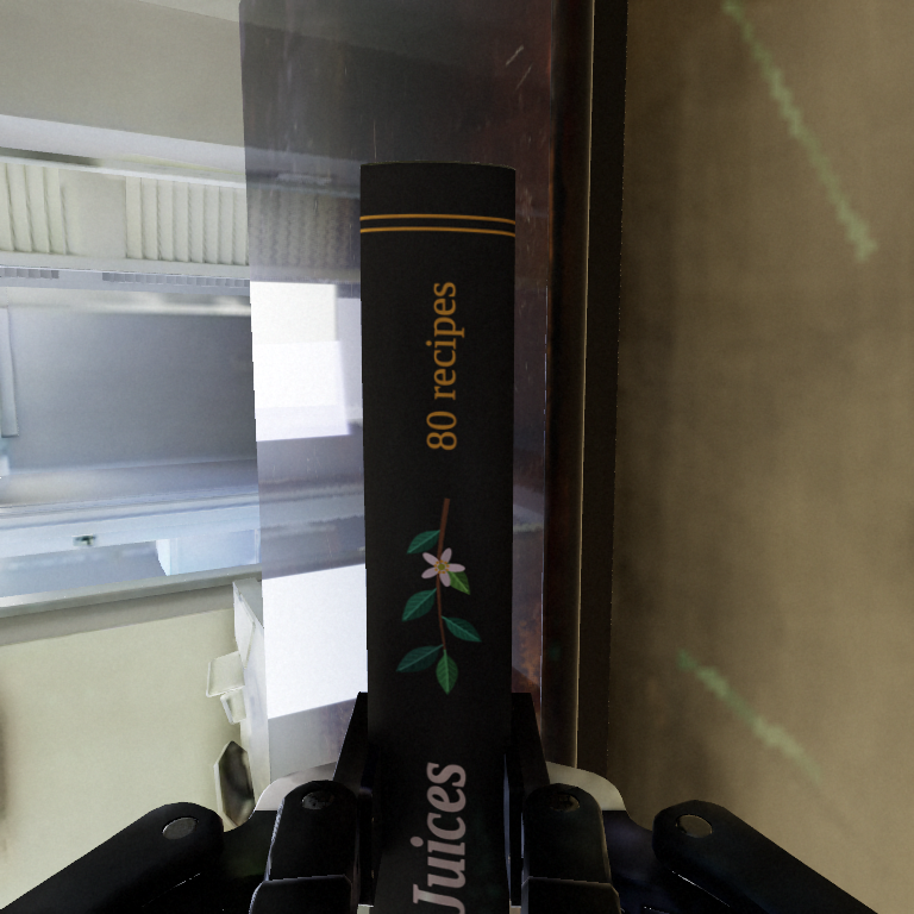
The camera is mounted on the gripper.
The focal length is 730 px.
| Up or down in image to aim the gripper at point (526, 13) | up |
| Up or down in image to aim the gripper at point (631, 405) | up |
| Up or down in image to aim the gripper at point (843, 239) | up |
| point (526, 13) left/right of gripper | right |
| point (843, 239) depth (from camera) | 29.6 centimeters |
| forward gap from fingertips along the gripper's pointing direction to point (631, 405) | 26.4 centimeters |
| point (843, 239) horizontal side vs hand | right |
